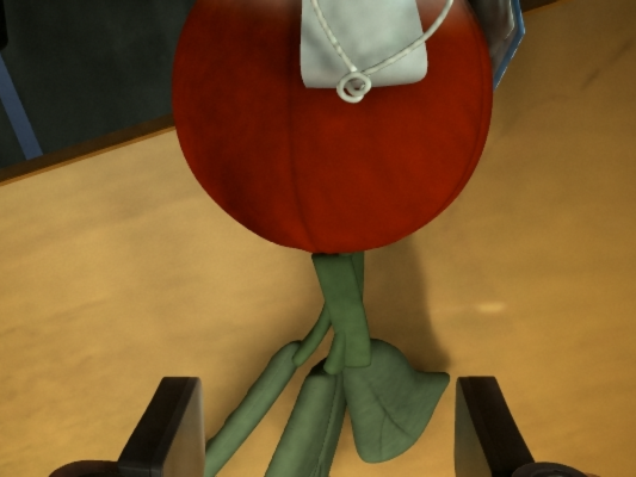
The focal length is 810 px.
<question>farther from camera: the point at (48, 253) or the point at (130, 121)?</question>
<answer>Looks like the point at (130, 121).</answer>
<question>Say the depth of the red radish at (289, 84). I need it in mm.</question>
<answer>Around 164 mm.</answer>
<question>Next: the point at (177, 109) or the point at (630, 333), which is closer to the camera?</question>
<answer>It looks like the point at (177, 109) is nearer.</answer>
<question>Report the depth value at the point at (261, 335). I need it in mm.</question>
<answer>The depth is 273 mm.</answer>
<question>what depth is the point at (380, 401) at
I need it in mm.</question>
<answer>The depth is 236 mm.</answer>
